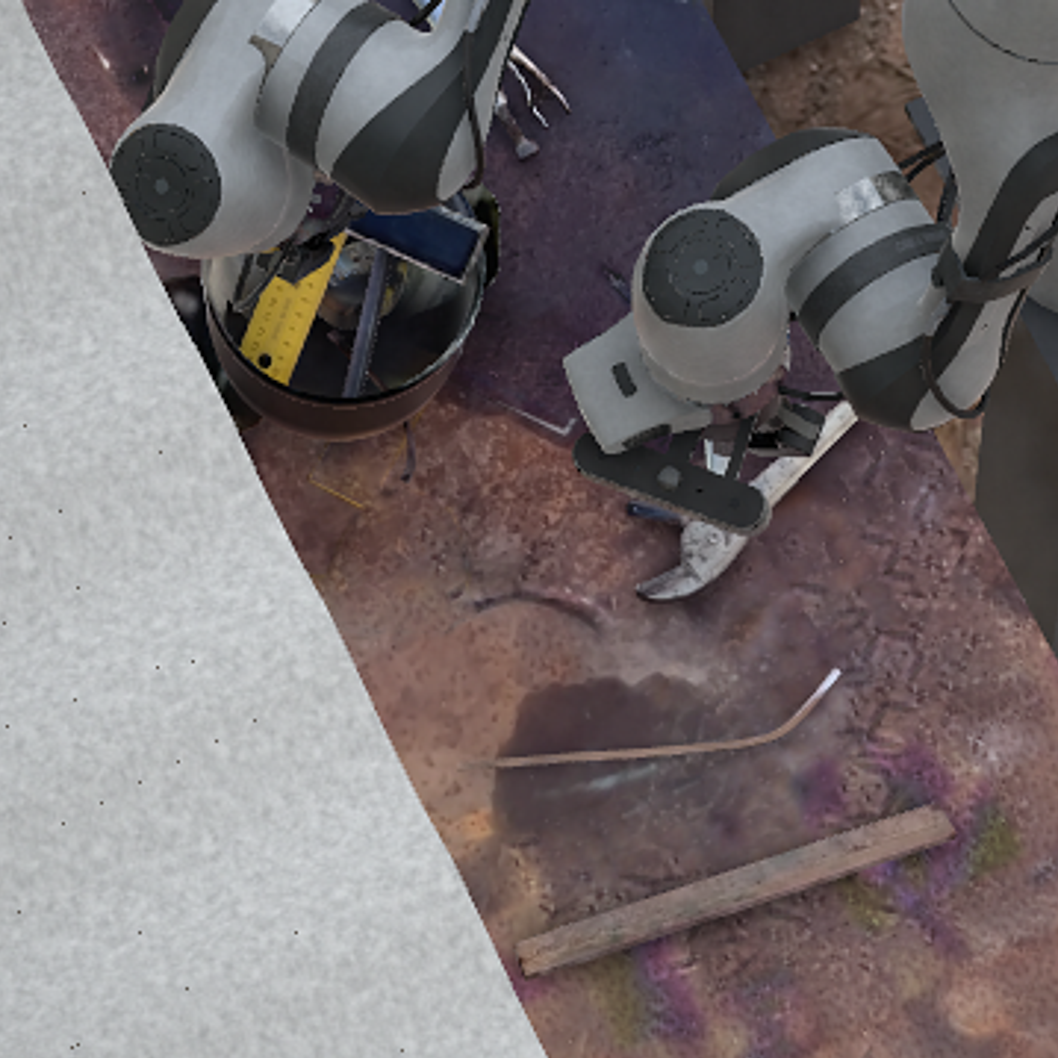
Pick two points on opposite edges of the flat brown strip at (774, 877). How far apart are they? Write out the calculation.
Real span ≈ 28.0 cm
Opposite edges: (518, 963), (948, 819)
Span in pixels = √((948 - 518)² + (963 - 819)²) = 453 px
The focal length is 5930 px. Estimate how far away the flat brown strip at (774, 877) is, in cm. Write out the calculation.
Depth = focal length · real span / span in pixels = 5930 · 28.0 / 453 = 366.5 cm
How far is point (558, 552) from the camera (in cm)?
373.7
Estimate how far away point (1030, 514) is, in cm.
428.9
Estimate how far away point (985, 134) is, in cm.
322.9
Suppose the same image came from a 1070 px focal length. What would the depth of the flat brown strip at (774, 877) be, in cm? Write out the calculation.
Depth = focal length · real span / span in pixels = 1070 · 28.0 / 453 = 66.1 cm
